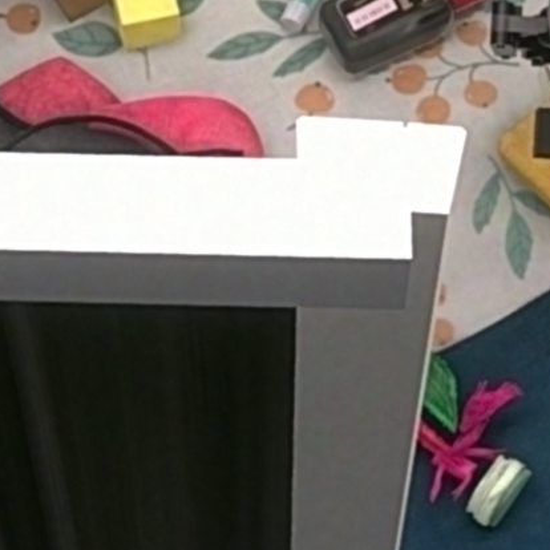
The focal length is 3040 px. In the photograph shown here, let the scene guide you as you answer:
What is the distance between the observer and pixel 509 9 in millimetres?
1680

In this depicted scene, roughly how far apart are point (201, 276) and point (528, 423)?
3.644ft

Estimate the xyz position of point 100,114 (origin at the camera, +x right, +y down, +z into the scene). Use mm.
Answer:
(-105, -97, 1832)

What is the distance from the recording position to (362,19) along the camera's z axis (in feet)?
6.107

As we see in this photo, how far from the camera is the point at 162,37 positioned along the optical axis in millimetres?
1887

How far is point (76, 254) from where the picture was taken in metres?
0.696

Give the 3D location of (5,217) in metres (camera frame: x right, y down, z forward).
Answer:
(-0.062, -0.013, 0.697)

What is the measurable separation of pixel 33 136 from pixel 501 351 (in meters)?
0.309

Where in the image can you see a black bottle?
(366, 8)

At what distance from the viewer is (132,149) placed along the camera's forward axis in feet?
6.014

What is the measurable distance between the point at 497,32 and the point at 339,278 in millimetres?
988

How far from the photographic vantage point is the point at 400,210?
27.46 inches

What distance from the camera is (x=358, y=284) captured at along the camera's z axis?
0.709 m

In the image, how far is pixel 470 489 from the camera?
178.6cm
